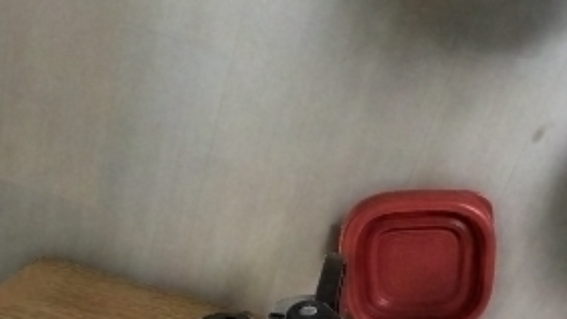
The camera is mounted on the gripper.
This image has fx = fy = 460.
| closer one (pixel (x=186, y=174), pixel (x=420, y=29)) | Pixel (x=420, y=29) |
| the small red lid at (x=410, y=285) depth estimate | 19.4cm |
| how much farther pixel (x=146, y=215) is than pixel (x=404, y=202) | 3.2cm |
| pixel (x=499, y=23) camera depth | 17.2cm |
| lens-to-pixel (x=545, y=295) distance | 19.0cm |
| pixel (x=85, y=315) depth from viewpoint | 18.9cm |
